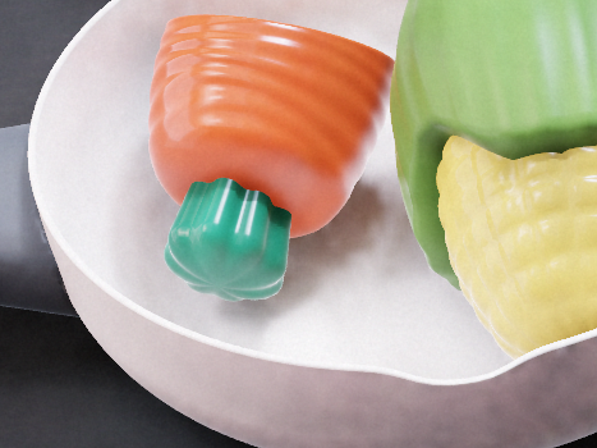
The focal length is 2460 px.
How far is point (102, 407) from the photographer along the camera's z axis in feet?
1.192

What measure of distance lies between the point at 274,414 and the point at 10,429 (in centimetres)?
5.3

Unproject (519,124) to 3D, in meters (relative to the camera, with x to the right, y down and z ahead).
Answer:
(0.030, -0.013, 0.333)

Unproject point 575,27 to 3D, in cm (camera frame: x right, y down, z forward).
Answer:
(3.8, -2.7, 33.9)

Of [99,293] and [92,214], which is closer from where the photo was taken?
[99,293]

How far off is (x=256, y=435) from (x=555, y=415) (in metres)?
0.041

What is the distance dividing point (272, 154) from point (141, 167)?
0.040 m

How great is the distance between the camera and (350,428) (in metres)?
0.324

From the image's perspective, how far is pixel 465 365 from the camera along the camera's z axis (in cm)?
35.8

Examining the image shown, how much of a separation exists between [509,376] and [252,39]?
0.241ft

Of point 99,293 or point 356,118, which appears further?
point 356,118

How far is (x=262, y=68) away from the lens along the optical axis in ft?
1.178

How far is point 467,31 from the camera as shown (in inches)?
13.60

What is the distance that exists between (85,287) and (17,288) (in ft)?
0.061

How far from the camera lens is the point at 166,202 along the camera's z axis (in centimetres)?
39.0

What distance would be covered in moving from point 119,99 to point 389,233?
0.158 feet

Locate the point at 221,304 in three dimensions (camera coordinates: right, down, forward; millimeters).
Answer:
(-12, 12, 373)

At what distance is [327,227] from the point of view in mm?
385

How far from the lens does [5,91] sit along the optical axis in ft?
1.396

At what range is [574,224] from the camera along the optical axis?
33.0cm
